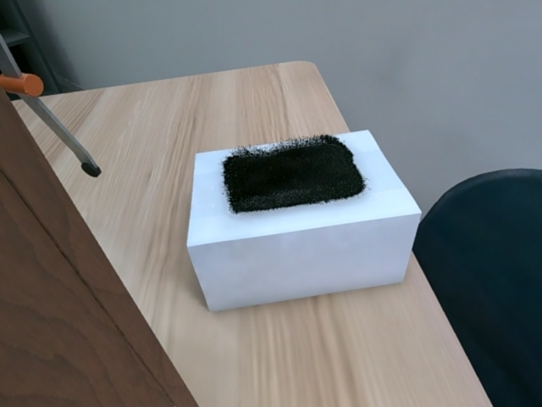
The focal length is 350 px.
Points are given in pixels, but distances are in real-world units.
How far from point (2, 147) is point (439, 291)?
1.167 feet

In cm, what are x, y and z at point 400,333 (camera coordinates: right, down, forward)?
(9.2, 9.2, 25.1)

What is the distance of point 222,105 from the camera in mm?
563

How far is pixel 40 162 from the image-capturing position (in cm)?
6.9

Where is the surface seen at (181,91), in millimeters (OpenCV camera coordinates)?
(-157, -197, 624)

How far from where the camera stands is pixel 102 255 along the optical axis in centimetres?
8.8

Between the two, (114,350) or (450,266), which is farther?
(450,266)

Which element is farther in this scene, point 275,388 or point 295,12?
point 295,12

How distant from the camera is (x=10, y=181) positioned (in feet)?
0.213

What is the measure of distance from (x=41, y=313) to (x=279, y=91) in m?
0.547

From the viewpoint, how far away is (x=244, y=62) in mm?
1157

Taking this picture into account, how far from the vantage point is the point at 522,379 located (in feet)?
0.890

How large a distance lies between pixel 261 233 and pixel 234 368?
9.7 cm

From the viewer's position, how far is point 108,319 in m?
0.095

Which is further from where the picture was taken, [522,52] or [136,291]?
[522,52]

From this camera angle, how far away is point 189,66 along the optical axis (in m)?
1.403

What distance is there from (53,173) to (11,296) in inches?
1.00
